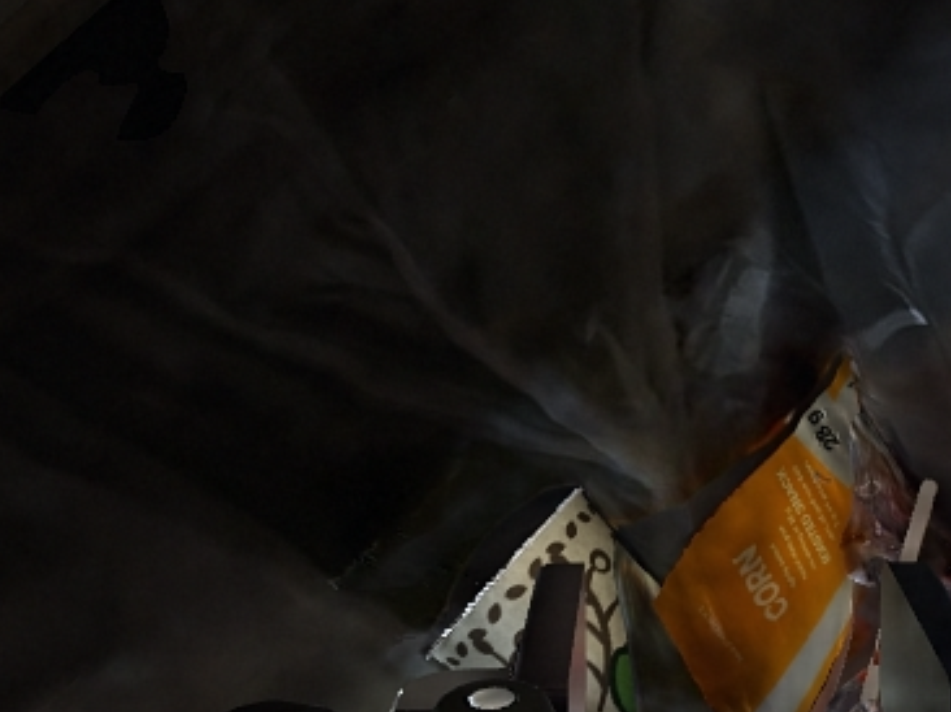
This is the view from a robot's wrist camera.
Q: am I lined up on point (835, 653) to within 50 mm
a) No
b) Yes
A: a
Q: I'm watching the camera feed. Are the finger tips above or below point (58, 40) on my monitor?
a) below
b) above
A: a
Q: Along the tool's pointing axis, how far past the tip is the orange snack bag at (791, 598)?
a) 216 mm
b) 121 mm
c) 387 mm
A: a
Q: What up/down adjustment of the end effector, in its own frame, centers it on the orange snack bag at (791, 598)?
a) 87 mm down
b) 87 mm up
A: a
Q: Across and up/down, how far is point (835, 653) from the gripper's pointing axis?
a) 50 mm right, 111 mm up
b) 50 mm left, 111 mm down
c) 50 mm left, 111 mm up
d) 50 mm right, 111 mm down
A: d
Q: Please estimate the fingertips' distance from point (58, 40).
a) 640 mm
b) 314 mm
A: b
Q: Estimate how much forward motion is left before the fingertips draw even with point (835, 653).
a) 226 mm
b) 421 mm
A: a
